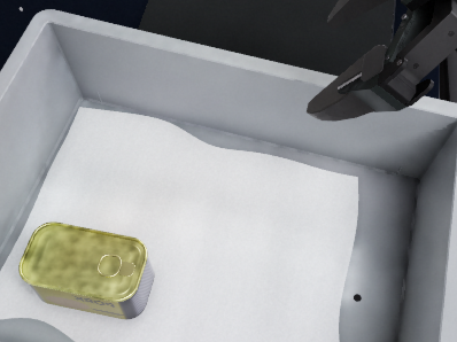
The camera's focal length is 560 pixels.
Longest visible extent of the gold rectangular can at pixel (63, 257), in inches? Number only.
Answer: 4.2
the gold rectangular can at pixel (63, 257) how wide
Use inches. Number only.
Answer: 2.8
